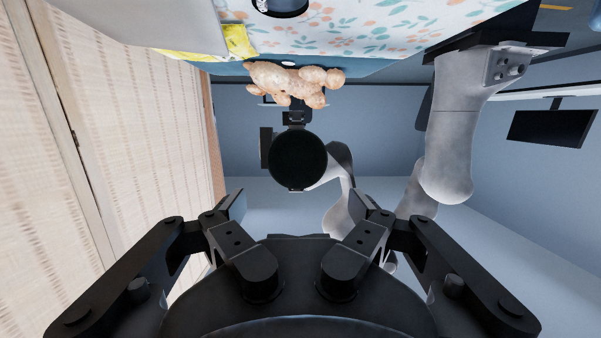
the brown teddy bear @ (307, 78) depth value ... 0.67 m
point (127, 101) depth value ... 0.51 m
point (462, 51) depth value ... 0.42 m
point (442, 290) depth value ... 0.07 m
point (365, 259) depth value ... 0.06 m
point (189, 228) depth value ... 0.10 m
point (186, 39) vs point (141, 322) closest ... Point (141, 322)
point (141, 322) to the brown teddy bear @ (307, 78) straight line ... 0.73 m
